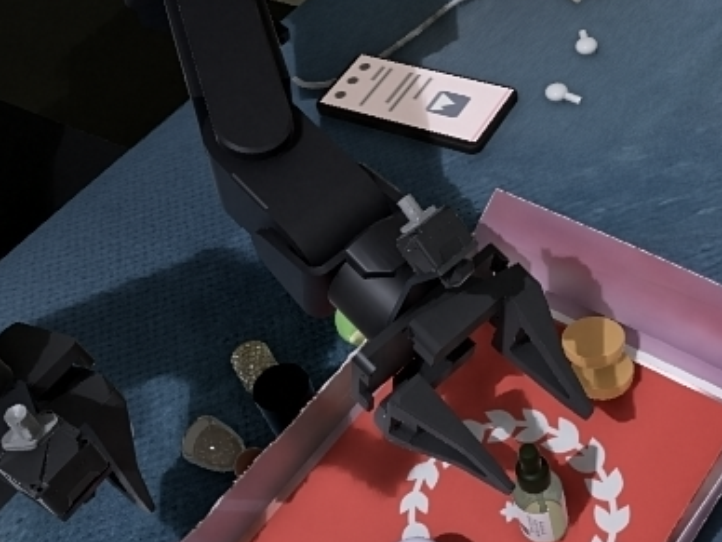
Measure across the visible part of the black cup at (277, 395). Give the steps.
Actual span ≈ 3.8 cm
Endpoints: (262, 412), (304, 369)
Apparent span = √((304 - 262)² + (412 - 369)²) = 60 px
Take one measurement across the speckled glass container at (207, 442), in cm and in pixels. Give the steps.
Actual span ≈ 3.6 cm
Endpoints: (186, 430), (235, 459)
Apparent span = √((235 - 186)² + (459 - 430)²) = 57 px
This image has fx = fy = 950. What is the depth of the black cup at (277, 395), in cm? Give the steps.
Depth = focal length × actual span / apparent span = 950 × 3.8 / 60 = 60.2 cm
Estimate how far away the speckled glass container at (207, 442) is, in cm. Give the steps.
Depth = focal length × actual span / apparent span = 950 × 3.6 / 57 = 60.0 cm
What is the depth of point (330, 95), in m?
0.81
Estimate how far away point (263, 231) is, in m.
0.52
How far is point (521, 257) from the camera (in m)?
0.65
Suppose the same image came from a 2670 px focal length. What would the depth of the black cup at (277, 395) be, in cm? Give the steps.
Depth = focal length × actual span / apparent span = 2670 × 3.8 / 60 = 169.1 cm
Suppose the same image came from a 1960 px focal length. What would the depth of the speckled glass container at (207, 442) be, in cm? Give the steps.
Depth = focal length × actual span / apparent span = 1960 × 3.6 / 57 = 123.8 cm
